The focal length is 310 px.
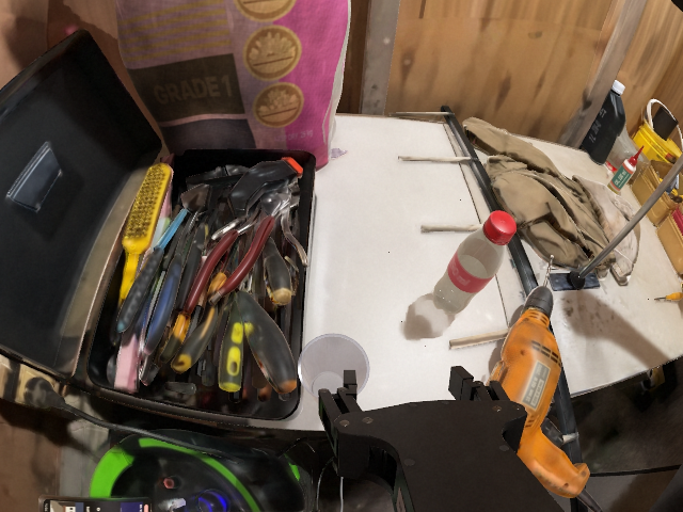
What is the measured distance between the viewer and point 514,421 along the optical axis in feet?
0.352

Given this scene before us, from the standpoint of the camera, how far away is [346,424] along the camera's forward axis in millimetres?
115

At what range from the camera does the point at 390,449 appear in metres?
0.099

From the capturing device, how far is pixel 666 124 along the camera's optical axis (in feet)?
1.663

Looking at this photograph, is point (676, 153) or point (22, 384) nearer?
point (22, 384)

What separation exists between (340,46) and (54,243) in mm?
432

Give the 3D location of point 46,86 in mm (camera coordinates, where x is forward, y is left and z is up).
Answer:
(220, 365, 209)

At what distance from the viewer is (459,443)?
96 mm

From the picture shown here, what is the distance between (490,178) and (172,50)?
55.8cm

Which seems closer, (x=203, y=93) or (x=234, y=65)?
(x=234, y=65)

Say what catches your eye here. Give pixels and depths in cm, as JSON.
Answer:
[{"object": "yellow wire brush", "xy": [157, 188], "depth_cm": 37.1}, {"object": "khaki cloth", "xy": [573, 226], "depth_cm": 43.1}, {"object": "dark grey-green screwdriver", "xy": [276, 371], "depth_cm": 23.7}, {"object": "clear water bottle", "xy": [454, 298], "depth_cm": 35.3}]

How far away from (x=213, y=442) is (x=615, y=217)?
72.6 cm

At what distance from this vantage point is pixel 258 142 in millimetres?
428

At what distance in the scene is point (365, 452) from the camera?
0.106 meters

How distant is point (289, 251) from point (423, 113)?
484 millimetres

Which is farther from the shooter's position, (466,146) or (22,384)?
(466,146)

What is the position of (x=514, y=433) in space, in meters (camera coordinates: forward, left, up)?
(0.108, -0.077, -0.079)

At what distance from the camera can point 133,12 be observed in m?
0.210
